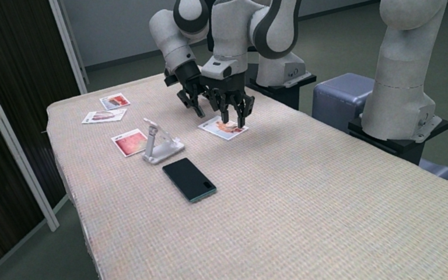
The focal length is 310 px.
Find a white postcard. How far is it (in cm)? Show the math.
Position in the image: (95, 116)
Edges: (85, 117), (123, 114)
Apparent size = sqrt((123 - 85)^2 + (117 - 114)^2) = 38 px
Real size: about 13.8 cm
Depth = focal length * real size / apparent size = 310 * 13.8 / 38 = 112.6 cm
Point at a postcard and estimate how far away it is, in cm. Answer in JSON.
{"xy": [226, 132], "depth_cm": 95.0}
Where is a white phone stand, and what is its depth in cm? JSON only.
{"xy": [168, 149], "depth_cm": 88.0}
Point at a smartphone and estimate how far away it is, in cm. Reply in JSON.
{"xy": [202, 186], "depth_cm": 72.7}
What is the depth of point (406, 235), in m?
0.573
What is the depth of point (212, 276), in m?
0.535
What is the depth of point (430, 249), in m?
0.544
